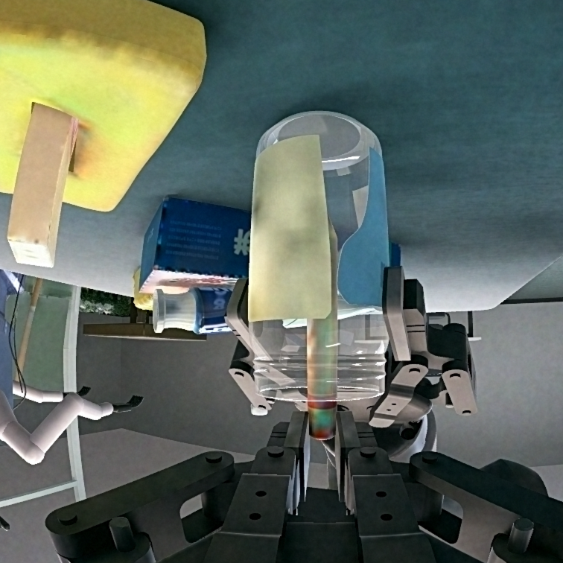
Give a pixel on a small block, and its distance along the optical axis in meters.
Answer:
(30, 219), 0.099 meters

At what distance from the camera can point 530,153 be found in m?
0.151

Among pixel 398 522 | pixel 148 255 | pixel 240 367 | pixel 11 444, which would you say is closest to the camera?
pixel 398 522

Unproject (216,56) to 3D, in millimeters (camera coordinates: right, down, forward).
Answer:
(-24, -78, 112)

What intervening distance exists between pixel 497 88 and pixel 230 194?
167mm

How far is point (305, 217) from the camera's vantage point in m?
0.127

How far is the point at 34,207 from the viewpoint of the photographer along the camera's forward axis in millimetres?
100

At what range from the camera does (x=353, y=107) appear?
13.9 cm

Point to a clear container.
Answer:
(345, 230)

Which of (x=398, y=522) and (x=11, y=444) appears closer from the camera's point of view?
(x=398, y=522)

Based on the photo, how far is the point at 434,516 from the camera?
0.087 m

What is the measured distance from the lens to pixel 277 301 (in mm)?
125

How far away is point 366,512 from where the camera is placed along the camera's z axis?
0.064m

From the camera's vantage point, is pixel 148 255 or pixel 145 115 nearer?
pixel 145 115

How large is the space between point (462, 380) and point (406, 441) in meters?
0.074

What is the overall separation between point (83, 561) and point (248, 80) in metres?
0.155

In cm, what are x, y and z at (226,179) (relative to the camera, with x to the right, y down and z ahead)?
(-3.3, -6.0, 21.0)

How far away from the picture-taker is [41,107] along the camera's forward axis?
0.307ft

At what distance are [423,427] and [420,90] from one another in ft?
0.623

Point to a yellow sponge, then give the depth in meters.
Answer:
(86, 29), 0.069 meters
